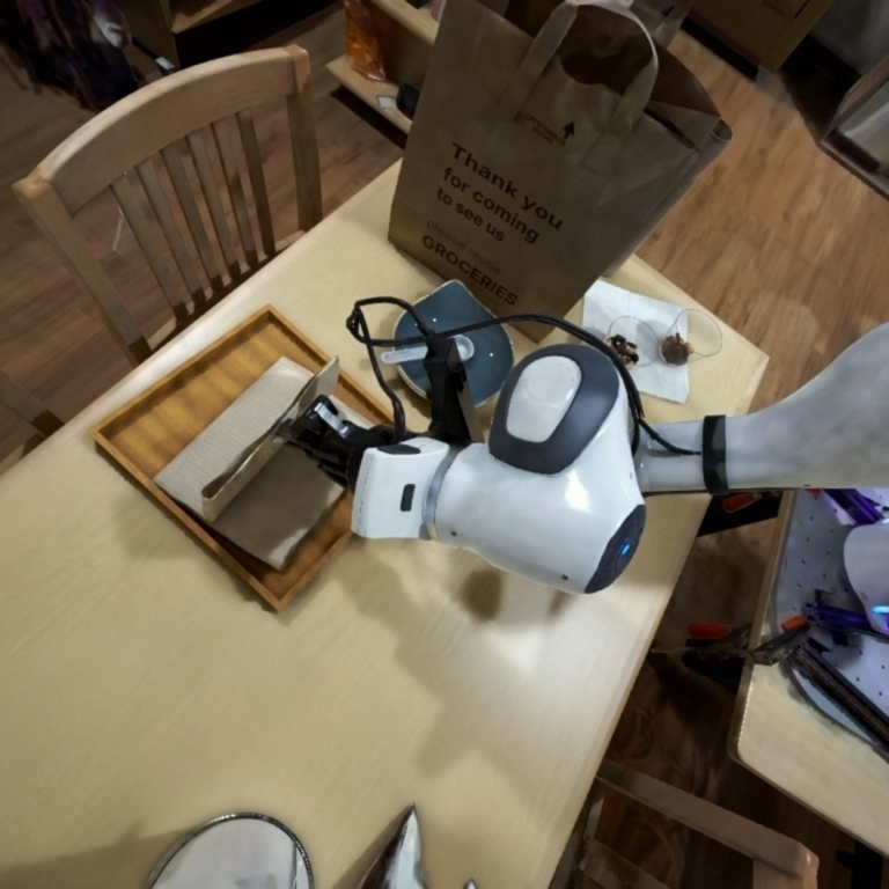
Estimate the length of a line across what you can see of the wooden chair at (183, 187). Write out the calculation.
True size: about 47.2 cm
Edge pixels: (71, 276), (311, 87)
Apparent size = sqrt((311 - 71)^2 + (276 - 87)^2) = 305 px
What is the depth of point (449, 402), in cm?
43.8
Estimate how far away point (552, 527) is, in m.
0.328
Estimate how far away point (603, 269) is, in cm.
65.4
